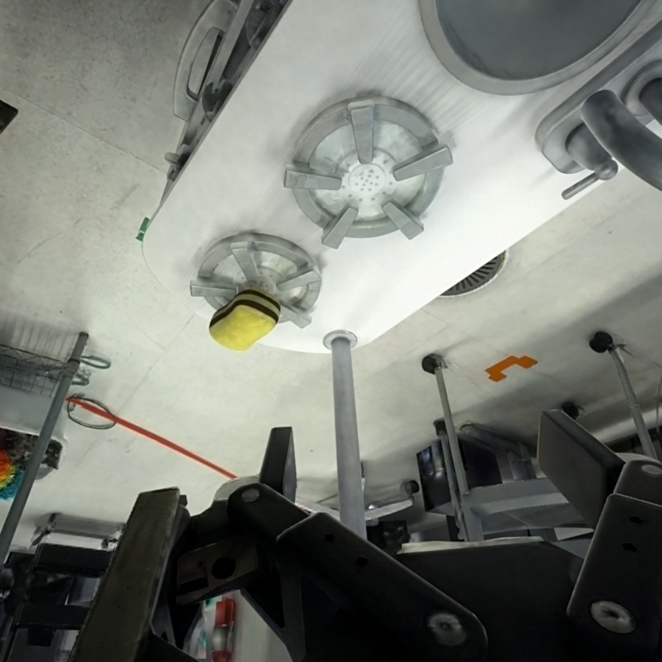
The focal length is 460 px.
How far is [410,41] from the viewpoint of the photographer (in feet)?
1.056

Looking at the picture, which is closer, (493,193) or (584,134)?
(584,134)

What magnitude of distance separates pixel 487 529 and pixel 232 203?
1417 mm

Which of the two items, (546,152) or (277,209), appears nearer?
(546,152)

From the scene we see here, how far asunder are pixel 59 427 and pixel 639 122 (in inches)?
54.94

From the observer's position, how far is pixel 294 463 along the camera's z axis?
157 mm

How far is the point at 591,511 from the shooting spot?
0.129 metres

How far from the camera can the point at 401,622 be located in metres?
0.071

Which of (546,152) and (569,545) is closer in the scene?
(546,152)

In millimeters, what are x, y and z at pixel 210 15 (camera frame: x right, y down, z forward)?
(-106, -278, 404)

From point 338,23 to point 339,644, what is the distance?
35.2 cm

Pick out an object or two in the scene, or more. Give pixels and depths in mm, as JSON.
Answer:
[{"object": "tap spout", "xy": [631, 148], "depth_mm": 240}, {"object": "tap knob", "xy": [602, 161], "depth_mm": 336}]

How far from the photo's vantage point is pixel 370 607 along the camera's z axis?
0.074 meters

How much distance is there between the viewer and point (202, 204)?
0.425 metres

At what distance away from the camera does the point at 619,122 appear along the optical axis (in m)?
0.245

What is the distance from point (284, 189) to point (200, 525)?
1.148 ft

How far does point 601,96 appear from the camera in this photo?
10.24 inches

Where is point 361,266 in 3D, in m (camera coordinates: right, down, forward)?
(0.032, -0.070, 0.492)
